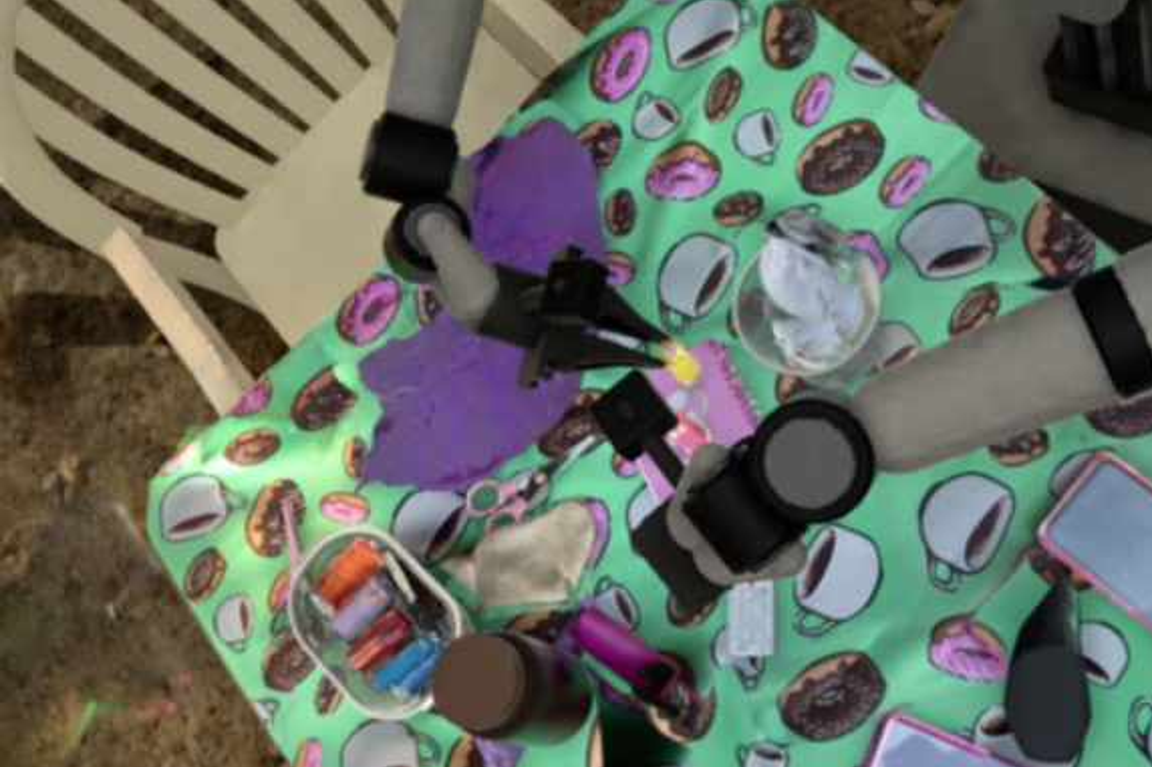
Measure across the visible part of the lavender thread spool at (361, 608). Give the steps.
Actual size ≈ 6.1 cm
Edge pixels: (334, 636), (388, 582)
Apparent size = √((388 − 334)² + (636 − 582)²) = 76 px
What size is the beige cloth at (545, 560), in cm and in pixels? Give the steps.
Actual size ≈ 11.2 cm
Edge pixels: (469, 591), (593, 541)
Apparent size = √((593 − 469)² + (591 − 541)²) = 134 px
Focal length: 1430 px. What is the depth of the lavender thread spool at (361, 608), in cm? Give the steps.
Depth = focal length × actual size ÷ apparent size = 1430 × 6.1 ÷ 76 = 114.8 cm
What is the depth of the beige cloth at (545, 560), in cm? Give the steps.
Depth = focal length × actual size ÷ apparent size = 1430 × 11.2 ÷ 134 = 119.5 cm
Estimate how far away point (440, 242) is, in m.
1.010
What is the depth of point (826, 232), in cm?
103.1
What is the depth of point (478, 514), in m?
1.186
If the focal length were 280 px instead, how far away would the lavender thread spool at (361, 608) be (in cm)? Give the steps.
Depth = focal length × actual size ÷ apparent size = 280 × 6.1 ÷ 76 = 22.5 cm
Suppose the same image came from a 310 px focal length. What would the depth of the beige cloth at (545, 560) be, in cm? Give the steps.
Depth = focal length × actual size ÷ apparent size = 310 × 11.2 ÷ 134 = 25.9 cm
